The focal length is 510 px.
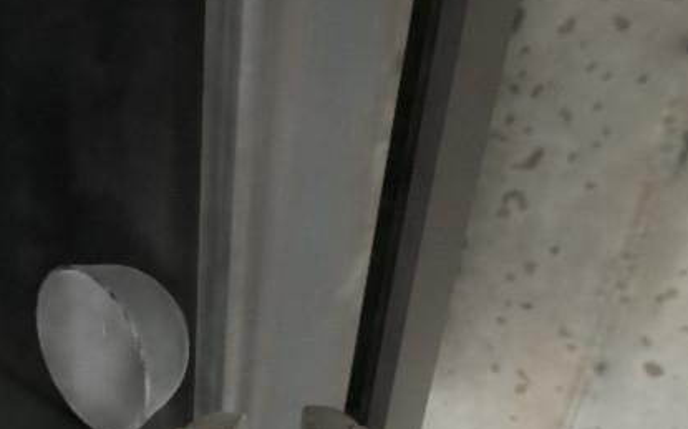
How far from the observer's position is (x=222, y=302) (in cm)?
21.1

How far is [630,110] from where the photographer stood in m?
0.58

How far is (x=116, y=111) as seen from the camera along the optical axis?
1.246ft

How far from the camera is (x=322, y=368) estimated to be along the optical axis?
1.010ft

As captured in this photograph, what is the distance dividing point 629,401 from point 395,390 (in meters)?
0.33

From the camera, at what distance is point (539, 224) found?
25.17 inches

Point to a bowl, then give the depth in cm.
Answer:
(105, 333), 39.2 cm

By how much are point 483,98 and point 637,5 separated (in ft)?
0.71

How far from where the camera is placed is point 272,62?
0.671ft

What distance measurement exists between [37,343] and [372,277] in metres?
0.37

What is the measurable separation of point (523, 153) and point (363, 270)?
37.9cm

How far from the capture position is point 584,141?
608mm

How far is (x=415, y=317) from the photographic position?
462 millimetres

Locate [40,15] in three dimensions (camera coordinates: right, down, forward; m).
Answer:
(-0.245, -0.152, 0.406)

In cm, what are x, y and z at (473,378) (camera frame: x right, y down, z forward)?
(17.1, 23.5, 70.1)
